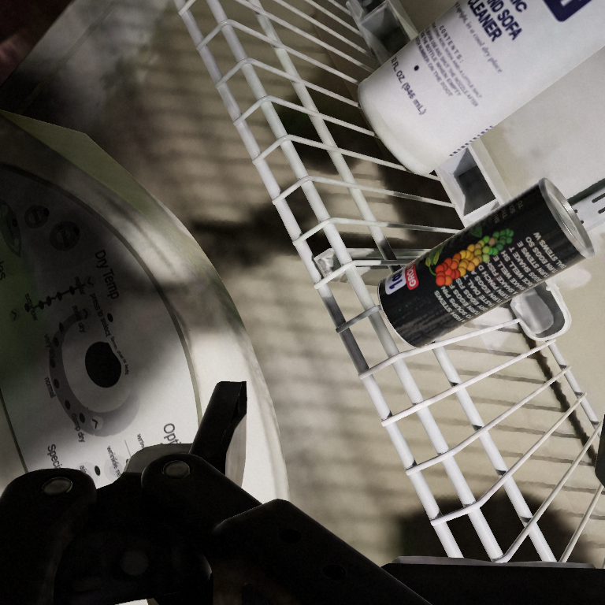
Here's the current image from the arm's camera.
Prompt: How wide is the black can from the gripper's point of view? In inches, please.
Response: 1.5 inches

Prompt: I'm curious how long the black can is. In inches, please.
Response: 3.9 inches

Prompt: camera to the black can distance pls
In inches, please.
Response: 11.7 inches

